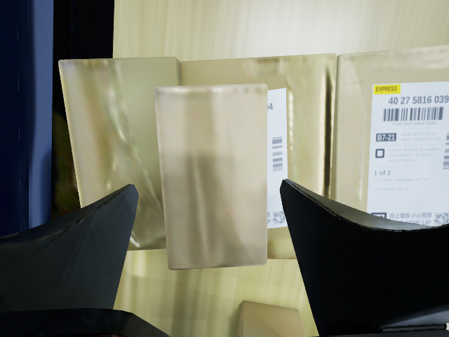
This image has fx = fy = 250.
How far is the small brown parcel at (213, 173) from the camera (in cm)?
18.3
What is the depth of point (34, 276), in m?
0.07
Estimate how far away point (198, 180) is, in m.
0.18
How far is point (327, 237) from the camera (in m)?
0.10
